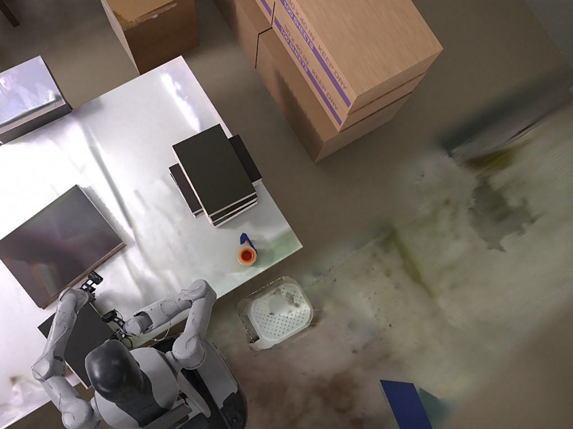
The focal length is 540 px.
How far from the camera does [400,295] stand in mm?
3673

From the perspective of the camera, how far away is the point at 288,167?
375.9 cm

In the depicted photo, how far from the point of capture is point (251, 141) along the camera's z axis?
3.77 metres

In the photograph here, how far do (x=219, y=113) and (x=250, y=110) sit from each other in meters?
0.21

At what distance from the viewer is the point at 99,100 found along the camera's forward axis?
9.554 feet

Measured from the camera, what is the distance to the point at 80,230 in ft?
9.00

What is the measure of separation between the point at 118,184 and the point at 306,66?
1.28 m

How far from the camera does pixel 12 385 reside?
8.596ft

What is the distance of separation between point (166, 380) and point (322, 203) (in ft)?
6.21

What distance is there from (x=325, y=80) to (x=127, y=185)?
1.23m

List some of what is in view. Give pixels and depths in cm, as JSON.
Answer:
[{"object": "tape roll", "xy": [247, 257], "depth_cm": 283.2}, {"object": "dark grey board", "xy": [52, 299], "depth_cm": 270.1}, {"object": "white plastic stool", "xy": [271, 310], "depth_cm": 302.9}]

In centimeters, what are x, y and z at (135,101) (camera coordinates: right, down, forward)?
(-81.1, -60.6, 293.0)

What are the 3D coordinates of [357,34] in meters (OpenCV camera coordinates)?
(0.370, -0.944, 2.850)

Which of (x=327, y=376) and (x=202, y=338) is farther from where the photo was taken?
(x=327, y=376)

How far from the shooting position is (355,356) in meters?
3.57

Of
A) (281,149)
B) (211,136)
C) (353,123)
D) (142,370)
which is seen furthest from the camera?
(281,149)

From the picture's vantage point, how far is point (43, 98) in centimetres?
276.3

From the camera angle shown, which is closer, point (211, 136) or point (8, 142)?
point (211, 136)
